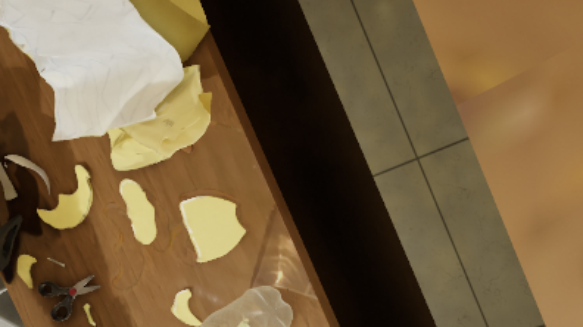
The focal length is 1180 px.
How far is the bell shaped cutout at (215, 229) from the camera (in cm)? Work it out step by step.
True size ≈ 9.4 cm
Opposite edges: (203, 196), (224, 254)
Size in the image = √((224 − 203)² + (254 − 196)²) = 62 px
Depth = focal length × true size / size in the image = 1180 × 9.4 / 62 = 178.9 cm
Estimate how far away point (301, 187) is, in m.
1.85
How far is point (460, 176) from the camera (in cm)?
231.5
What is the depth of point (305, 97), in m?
1.93
